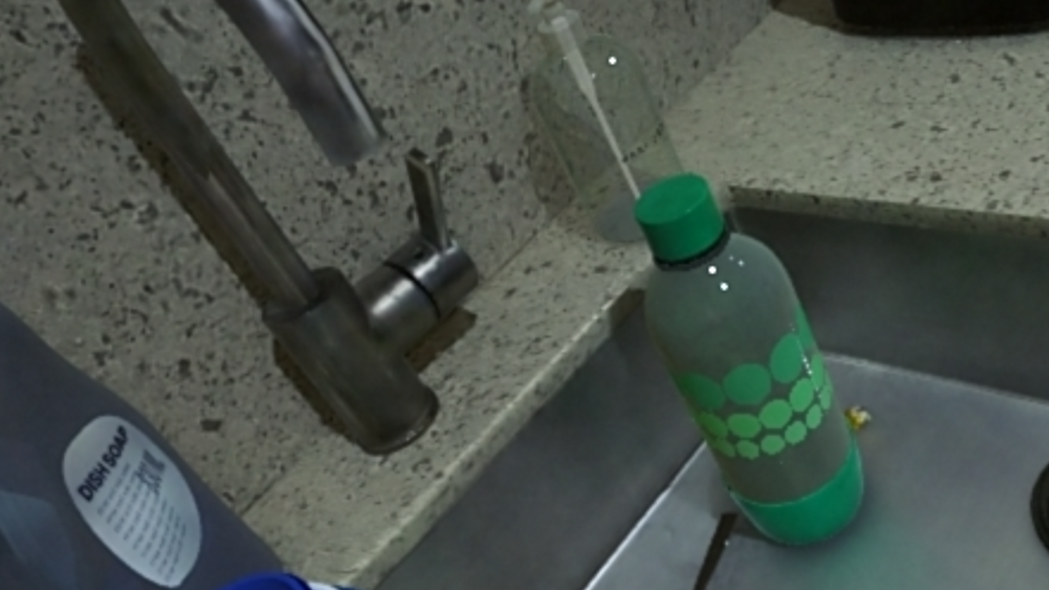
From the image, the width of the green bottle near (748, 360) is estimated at 0.082 m.
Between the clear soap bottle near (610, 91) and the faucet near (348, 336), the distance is 0.218 m.
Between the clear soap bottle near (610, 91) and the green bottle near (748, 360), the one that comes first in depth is the green bottle.
